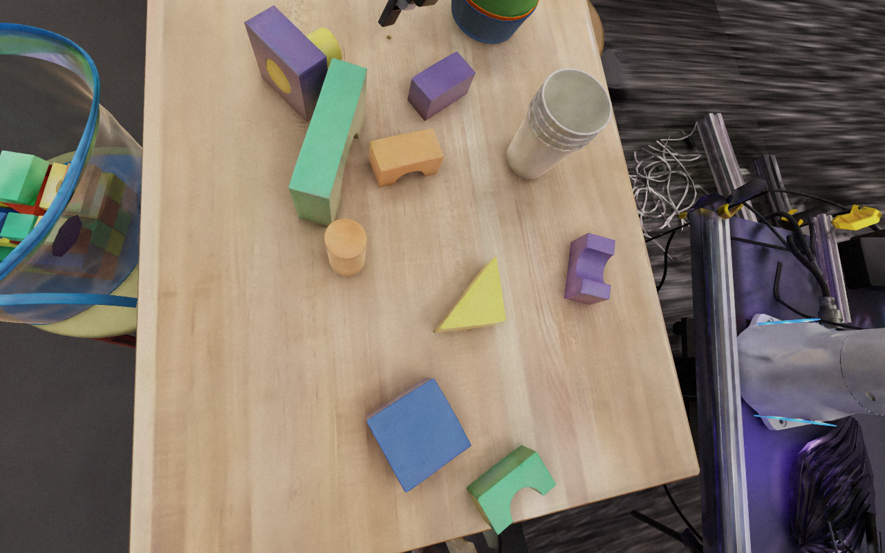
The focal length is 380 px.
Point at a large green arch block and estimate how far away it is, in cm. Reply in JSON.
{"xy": [329, 143], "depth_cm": 36.4}
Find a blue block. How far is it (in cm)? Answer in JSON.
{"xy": [426, 430], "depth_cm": 36.2}
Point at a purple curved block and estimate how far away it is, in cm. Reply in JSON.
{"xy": [590, 257], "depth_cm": 46.2}
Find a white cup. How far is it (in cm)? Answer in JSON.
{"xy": [574, 104], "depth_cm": 43.3}
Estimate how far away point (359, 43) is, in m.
0.484
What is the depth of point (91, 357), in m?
1.166
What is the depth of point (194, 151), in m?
0.408
